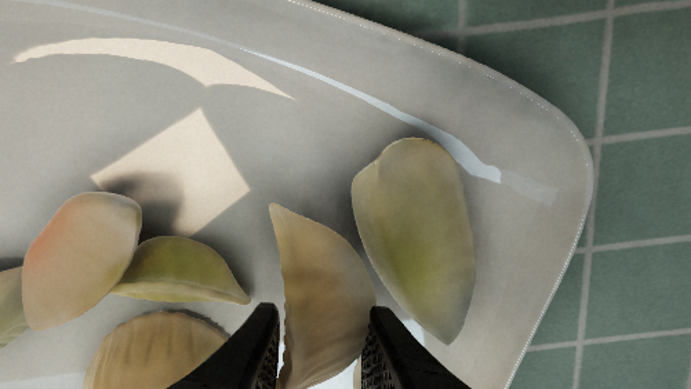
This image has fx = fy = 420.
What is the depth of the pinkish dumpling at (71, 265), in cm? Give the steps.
True size ≈ 4.7 cm
Endpoints: (27, 322), (126, 197)
Size in the image = √((126 - 27)² + (322 - 197)²) = 159 px
Distance from the camera = focal length × true size / size in the image = 420 × 4.7 / 159 = 12.4 cm
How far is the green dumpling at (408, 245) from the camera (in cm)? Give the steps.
True size ≈ 3.3 cm
Endpoints: (368, 255), (472, 231)
Size in the image = √((472 - 368)² + (255 - 231)²) = 107 px
Distance from the camera = focal length × true size / size in the image = 420 × 3.3 / 107 = 13.0 cm
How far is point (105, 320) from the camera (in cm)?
14.7
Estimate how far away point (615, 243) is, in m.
0.152
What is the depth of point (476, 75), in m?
0.110
